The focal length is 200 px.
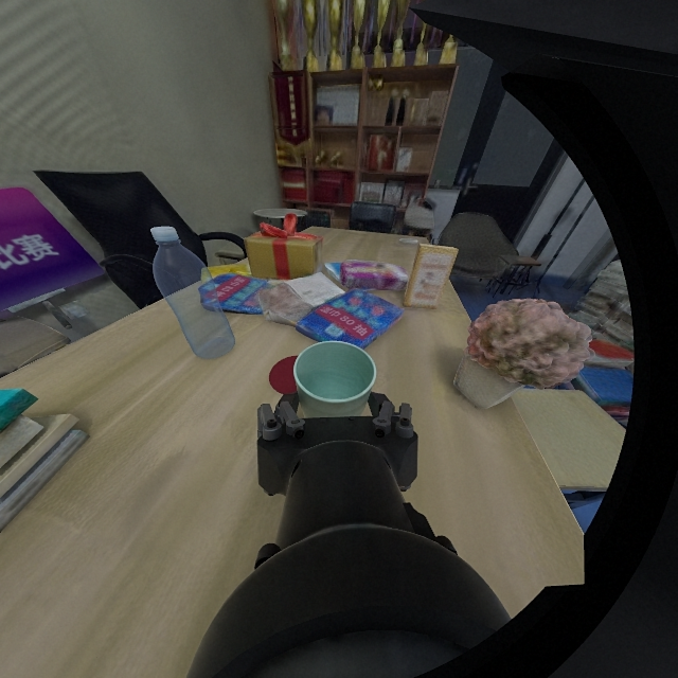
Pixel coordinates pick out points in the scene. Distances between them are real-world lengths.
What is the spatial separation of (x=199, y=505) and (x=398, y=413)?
0.233 m

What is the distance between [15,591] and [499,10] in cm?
38.4

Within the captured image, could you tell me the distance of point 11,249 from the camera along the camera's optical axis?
88.8cm

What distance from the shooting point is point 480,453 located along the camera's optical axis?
0.867 feet

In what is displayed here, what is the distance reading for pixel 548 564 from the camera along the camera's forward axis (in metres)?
0.189

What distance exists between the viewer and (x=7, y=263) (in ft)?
2.900

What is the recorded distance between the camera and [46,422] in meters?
0.234

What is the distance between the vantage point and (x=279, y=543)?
5.7 cm

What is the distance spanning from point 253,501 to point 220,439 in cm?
9.2

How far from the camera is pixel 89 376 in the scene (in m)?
0.331

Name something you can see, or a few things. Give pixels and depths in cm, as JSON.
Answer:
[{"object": "brownish flat packet", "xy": [283, 313], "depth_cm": 46.6}, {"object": "blue flat soft pack", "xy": [367, 319], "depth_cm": 45.7}, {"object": "light green cup", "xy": [331, 386], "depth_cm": 26.3}, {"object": "potted flowers", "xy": [534, 337], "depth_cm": 22.8}, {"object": "translucent plastic bottle", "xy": [197, 325], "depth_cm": 32.7}, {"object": "purple small package", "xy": [392, 280], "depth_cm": 63.0}]

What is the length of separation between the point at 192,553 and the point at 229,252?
2.027 meters

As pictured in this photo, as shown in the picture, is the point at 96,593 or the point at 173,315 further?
the point at 173,315

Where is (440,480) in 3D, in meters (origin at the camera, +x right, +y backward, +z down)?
(0.121, -0.238, 0.170)

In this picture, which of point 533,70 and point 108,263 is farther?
point 108,263

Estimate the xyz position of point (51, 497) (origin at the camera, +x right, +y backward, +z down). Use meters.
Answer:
(-0.304, -0.210, 0.167)

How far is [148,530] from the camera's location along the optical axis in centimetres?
19.4

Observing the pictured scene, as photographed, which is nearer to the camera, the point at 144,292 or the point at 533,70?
the point at 533,70
